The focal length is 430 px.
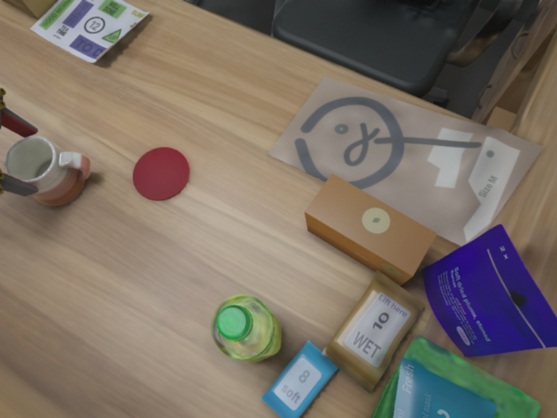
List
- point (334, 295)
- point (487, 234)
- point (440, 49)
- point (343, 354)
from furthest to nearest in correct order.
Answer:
1. point (440, 49)
2. point (334, 295)
3. point (343, 354)
4. point (487, 234)

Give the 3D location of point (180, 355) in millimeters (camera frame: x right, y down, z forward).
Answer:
(-130, 192, 559)

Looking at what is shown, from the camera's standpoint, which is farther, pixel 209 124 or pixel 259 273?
pixel 209 124

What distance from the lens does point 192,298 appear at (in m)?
0.58

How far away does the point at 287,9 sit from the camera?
1.15m

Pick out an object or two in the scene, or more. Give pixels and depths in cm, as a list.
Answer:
- small orange box (383,236): 51.9 cm
- white printed leaflet (69,31): 74.6 cm
- light blue pack (317,372): 52.6 cm
- brown packet (379,313): 53.4 cm

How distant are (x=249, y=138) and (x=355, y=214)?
22.3 cm

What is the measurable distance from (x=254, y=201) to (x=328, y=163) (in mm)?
122

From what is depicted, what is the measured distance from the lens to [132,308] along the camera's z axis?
1.911 feet

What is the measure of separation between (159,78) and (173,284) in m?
0.35

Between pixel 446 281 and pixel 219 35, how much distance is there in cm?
53.0

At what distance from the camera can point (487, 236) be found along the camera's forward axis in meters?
0.43

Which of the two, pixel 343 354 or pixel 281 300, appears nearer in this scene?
pixel 343 354

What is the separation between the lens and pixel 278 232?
1.993ft

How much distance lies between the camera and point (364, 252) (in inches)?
21.08

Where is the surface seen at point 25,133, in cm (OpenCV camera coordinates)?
(-35.6, -10.7, 59.0)

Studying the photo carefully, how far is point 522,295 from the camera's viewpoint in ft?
1.32

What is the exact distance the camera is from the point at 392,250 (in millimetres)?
513
